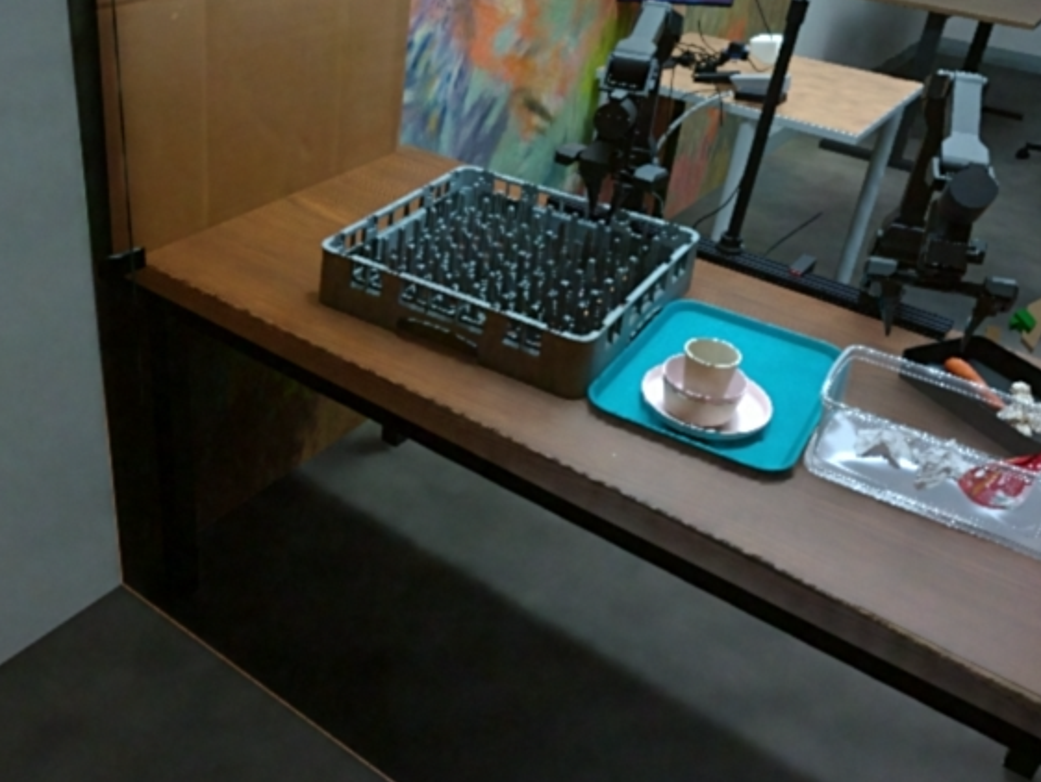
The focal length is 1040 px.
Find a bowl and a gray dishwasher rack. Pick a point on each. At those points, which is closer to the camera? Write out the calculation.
Bowl: pixel (697, 416), depth ~ 146.9 cm
Gray dishwasher rack: pixel (551, 269), depth ~ 171.9 cm
Comparison: 146.9 < 171.9
Closer: bowl
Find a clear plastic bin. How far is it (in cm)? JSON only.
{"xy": [917, 403], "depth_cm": 148.4}
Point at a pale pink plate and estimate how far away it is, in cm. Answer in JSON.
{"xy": [743, 427], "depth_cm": 149.2}
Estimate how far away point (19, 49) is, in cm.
155.0
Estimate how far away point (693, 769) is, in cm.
187.8
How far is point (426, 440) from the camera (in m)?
1.459
